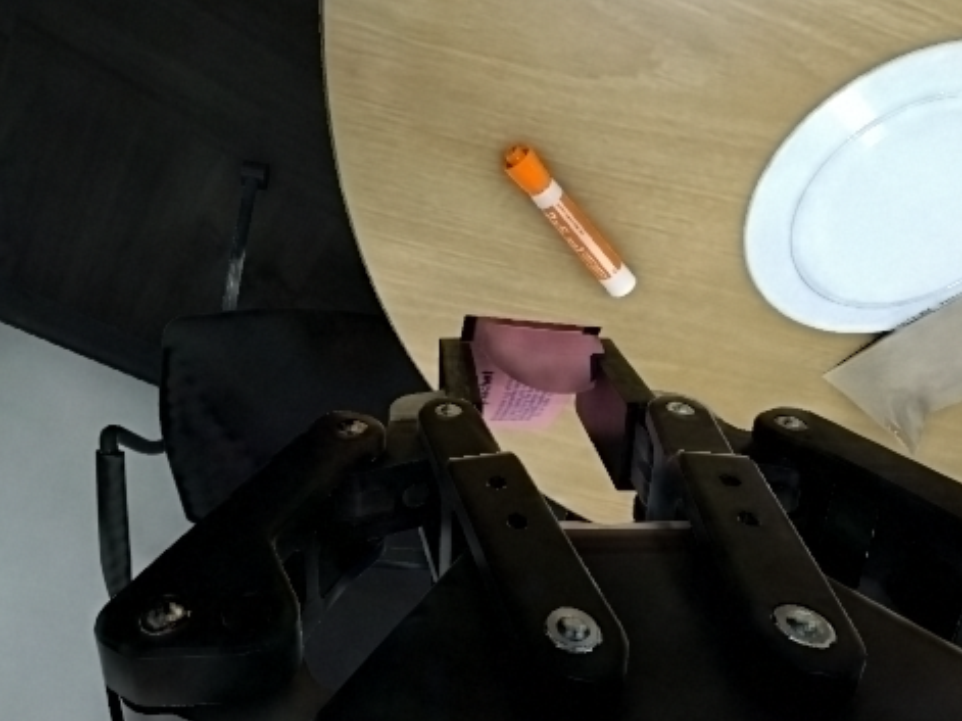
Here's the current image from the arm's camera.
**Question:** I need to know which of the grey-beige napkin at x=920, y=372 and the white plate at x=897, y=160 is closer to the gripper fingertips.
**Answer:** the white plate

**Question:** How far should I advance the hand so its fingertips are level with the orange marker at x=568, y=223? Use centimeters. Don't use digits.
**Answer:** twenty-three centimetres

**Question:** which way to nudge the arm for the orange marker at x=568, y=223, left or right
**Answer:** right

